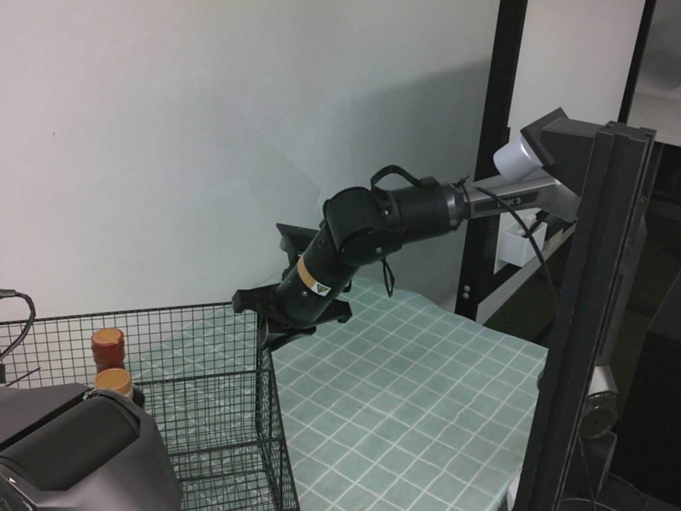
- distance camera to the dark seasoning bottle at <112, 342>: 719 mm.
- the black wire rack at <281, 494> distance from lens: 834 mm.
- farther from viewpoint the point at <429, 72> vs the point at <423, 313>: The point at <429, 72>.
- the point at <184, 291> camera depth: 1237 mm.
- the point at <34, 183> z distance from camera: 928 mm.
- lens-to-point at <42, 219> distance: 955 mm.
